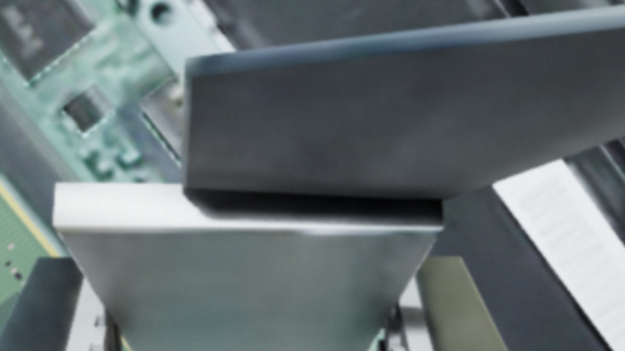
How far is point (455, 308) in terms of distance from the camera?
0.310 feet

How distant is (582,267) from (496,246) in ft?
0.046

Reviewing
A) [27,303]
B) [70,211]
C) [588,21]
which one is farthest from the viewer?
[27,303]

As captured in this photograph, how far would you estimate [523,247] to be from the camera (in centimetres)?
17.8

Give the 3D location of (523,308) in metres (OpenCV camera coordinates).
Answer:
(0.035, 0.022, 0.181)

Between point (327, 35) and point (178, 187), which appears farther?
point (327, 35)

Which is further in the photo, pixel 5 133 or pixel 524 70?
pixel 5 133

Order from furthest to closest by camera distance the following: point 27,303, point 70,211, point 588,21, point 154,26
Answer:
point 154,26, point 27,303, point 70,211, point 588,21

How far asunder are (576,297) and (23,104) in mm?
96

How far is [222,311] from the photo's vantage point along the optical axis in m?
0.094

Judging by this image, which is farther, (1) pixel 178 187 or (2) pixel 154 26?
(2) pixel 154 26

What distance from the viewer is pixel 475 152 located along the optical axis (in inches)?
2.46

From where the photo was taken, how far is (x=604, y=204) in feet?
0.571

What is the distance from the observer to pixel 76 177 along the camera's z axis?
0.558ft

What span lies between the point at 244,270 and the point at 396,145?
22 millimetres

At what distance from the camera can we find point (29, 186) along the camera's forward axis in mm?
169

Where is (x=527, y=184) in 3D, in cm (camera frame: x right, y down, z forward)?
(3.5, 0.1, 17.4)

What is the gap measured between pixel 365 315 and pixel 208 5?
0.287 ft

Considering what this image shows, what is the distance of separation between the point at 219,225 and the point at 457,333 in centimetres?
3.0

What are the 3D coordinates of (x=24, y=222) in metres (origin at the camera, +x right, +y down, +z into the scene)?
(-0.047, 0.008, 0.172)

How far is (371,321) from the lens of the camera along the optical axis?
0.324ft

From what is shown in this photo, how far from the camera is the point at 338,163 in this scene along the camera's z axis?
2.51 inches
